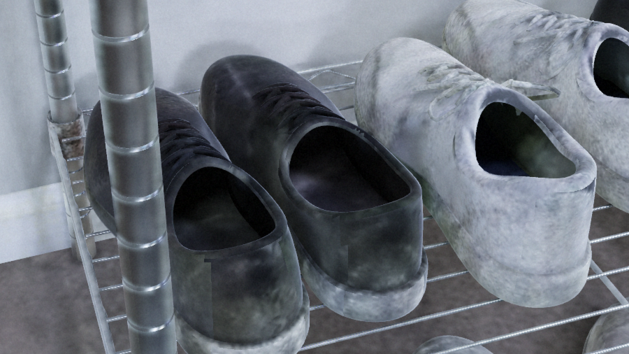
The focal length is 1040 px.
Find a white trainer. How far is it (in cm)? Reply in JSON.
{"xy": [514, 182], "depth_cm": 64.6}
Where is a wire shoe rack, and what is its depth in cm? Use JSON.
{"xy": [118, 24], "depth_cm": 37.5}
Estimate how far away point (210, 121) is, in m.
0.812
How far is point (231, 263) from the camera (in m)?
0.604
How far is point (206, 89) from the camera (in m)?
0.821
